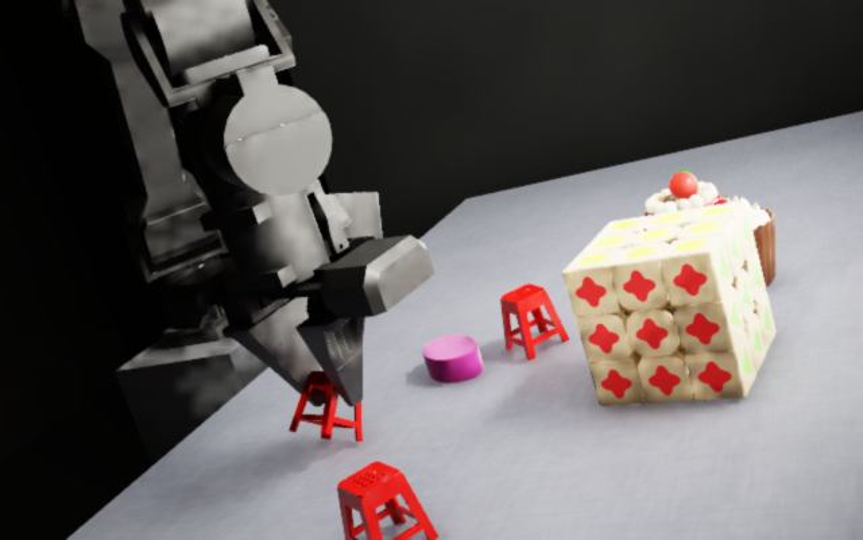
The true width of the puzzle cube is 116 mm.
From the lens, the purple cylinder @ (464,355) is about 731 mm away.
